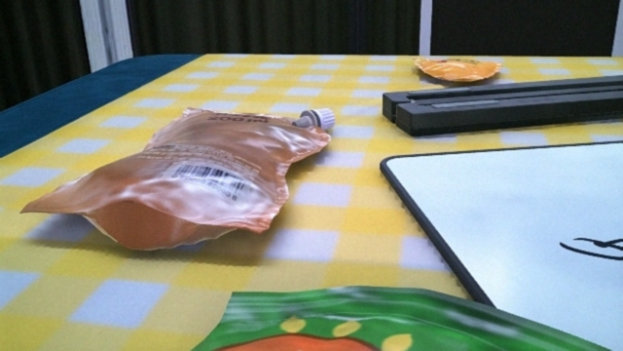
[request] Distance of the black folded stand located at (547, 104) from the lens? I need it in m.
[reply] ~0.401 metres.
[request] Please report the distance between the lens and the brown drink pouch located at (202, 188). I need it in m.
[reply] ~0.248 metres.
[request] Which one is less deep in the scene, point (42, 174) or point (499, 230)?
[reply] Point (499, 230).
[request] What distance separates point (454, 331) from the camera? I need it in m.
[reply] ~0.163 metres.
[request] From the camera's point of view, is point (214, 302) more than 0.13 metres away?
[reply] Yes.
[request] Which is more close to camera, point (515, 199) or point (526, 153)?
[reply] Point (515, 199).
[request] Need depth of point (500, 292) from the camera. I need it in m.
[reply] ~0.210 metres.
